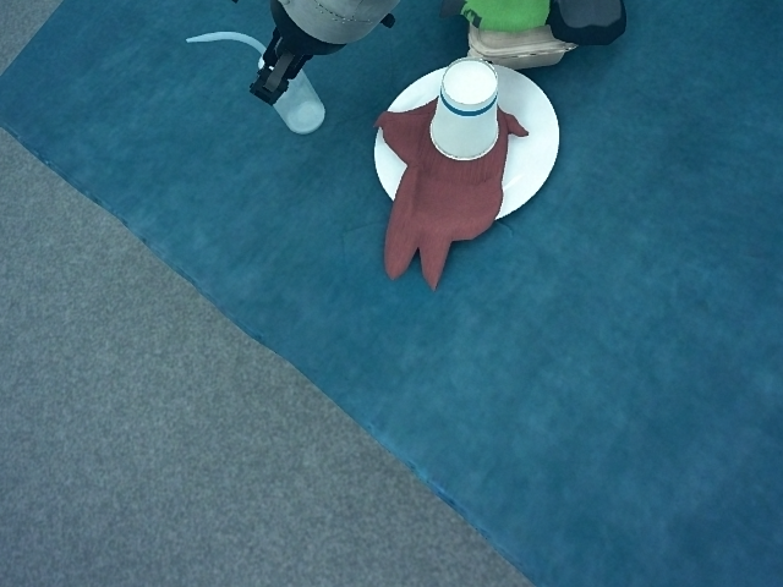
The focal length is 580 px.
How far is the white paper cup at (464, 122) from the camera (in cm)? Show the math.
True size ≈ 10.2 cm
Endpoints: (464, 57), (464, 160)
Size in pixels = 160 − 57 = 103 px
Depth = focal length × true size ÷ size in pixels = 580 × 10.2 ÷ 103 = 57.4 cm
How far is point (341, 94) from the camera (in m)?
0.712
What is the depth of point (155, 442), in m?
1.451
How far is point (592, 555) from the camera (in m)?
0.508
